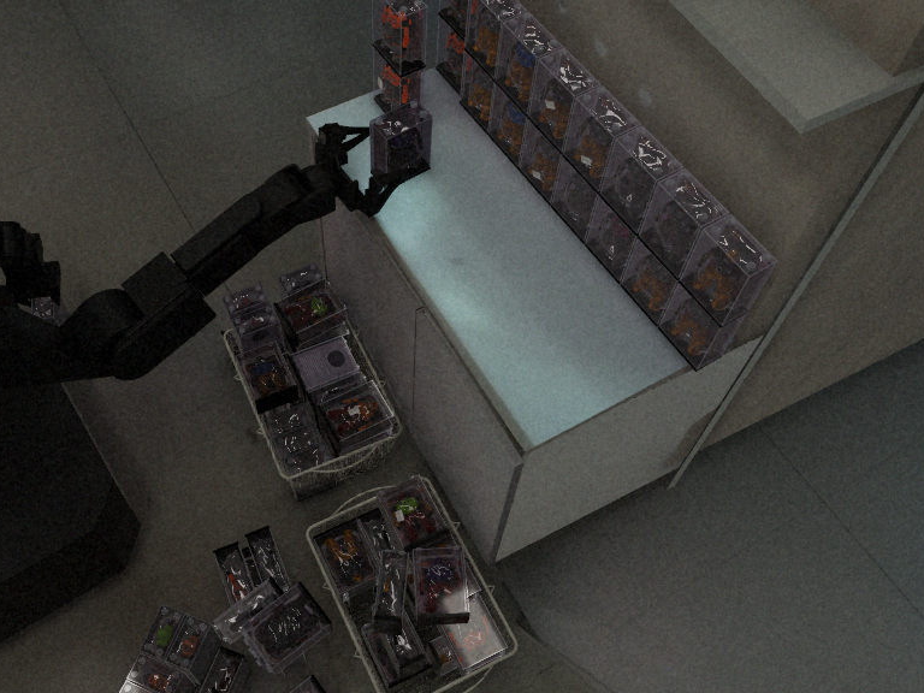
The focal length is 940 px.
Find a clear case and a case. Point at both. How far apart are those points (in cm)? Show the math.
Clear case: pixel (434, 584), depth ≈ 153.8 cm
Case: pixel (345, 428), depth ≈ 170.0 cm
Gap across the image ≈ 28.4 cm
Depth gap = 170.0 - 153.8 = 16.2 cm
Total distance = √(gap across the image² + depth gap²) = √(28.4² + 16.2²) = 32.7 cm
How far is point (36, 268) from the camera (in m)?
1.836
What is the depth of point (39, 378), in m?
1.268
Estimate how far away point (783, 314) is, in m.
1.330
